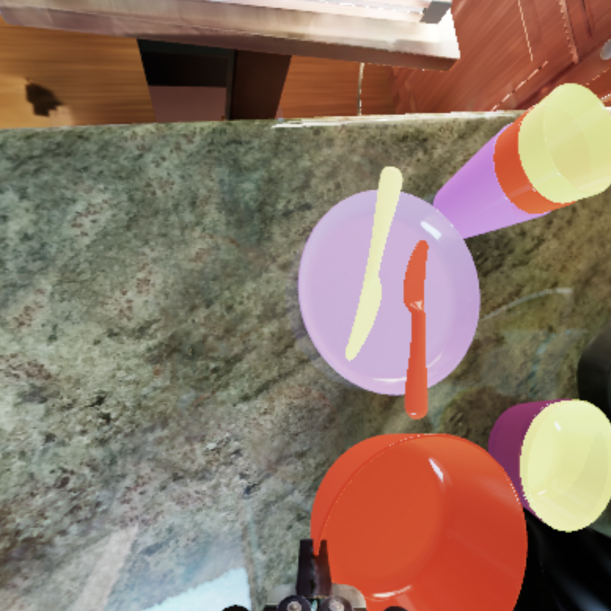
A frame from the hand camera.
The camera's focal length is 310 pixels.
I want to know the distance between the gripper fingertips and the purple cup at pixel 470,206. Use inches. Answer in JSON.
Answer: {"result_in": 11.3}
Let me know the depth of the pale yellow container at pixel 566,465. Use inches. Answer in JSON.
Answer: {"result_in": 13.1}
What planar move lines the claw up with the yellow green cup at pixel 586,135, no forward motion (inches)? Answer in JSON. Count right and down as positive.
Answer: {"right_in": 8.3, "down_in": -10.4}
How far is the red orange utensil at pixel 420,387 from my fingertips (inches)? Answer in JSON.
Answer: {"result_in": 6.5}
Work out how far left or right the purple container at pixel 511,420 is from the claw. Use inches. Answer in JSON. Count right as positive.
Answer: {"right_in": 7.8}
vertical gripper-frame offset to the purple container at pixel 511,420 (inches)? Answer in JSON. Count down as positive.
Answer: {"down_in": -1.2}
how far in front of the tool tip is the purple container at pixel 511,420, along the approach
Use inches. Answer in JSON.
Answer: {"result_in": 6.1}
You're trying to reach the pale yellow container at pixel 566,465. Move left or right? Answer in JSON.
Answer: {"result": "right"}
